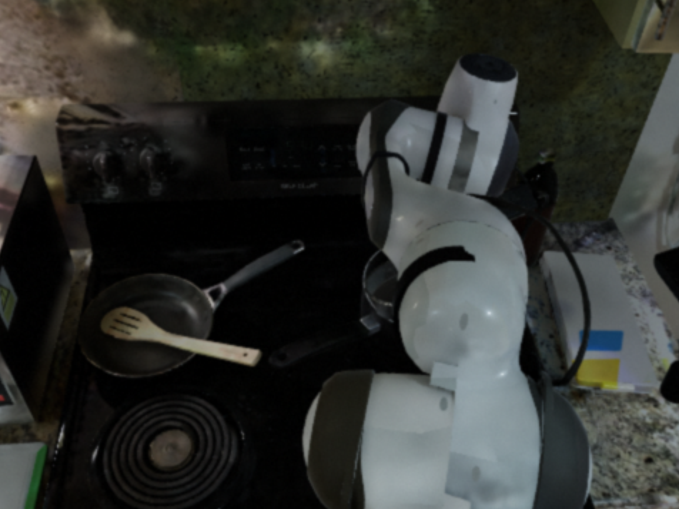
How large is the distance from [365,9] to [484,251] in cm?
67.4

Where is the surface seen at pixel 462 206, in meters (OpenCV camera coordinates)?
(0.107, -0.042, 0.621)

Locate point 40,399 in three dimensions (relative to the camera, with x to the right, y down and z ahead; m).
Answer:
(-0.474, 0.231, 1.139)

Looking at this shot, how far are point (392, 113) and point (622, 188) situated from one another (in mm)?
871

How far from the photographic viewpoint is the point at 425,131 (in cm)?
80.1

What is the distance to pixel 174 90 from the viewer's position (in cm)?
117.9

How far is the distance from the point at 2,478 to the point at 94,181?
0.476m

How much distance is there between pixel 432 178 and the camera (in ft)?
2.659

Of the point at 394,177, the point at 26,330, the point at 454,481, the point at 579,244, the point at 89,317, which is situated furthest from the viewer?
the point at 579,244

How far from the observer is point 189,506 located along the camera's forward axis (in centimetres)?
98.6

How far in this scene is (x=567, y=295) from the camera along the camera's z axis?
4.153 feet

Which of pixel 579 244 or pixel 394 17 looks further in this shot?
pixel 579 244

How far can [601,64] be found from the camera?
4.027 ft

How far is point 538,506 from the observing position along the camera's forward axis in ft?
1.640

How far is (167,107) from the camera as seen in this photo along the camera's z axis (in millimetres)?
1151

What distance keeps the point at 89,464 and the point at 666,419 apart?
0.908 metres

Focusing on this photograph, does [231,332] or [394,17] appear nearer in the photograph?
[394,17]
